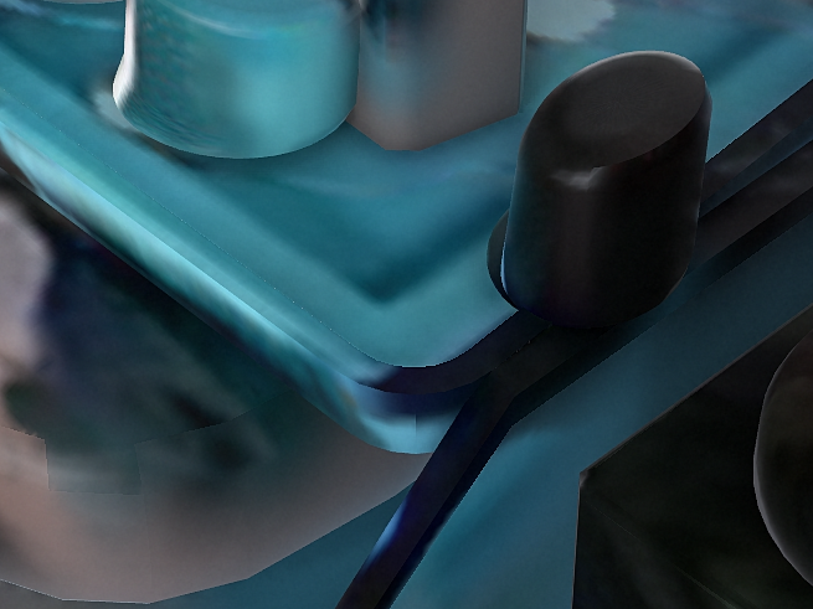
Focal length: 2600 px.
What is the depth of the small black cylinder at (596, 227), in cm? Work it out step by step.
Real span ≈ 6.5 cm
Opposite edges: (565, 327), (653, 51)
Span in pixels = √((653 - 565)² + (327 - 51)²) = 290 px
Distance from the camera = focal length × real span / span in pixels = 2600 × 6.5 / 290 = 58.3 cm
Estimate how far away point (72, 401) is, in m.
0.63
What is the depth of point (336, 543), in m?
0.73
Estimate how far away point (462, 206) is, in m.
0.62
